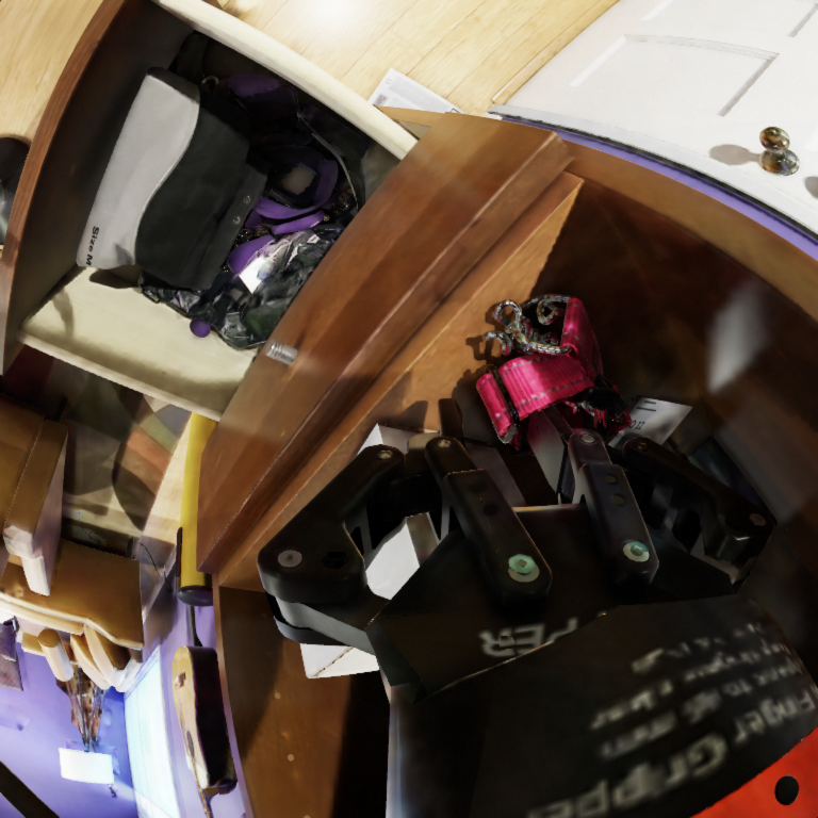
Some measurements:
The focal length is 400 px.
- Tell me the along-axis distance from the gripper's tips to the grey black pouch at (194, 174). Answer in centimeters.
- 16.6 centimetres
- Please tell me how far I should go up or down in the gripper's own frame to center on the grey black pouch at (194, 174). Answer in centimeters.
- 14.4 centimetres up
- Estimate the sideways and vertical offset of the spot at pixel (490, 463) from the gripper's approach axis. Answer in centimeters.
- 0.8 centimetres right; 4.0 centimetres down
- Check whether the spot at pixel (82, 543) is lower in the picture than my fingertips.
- yes
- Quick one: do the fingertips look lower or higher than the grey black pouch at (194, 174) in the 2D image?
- lower
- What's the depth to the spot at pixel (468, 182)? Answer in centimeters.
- 15.4 centimetres
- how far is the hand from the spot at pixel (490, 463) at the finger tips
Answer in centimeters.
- 4.8 centimetres
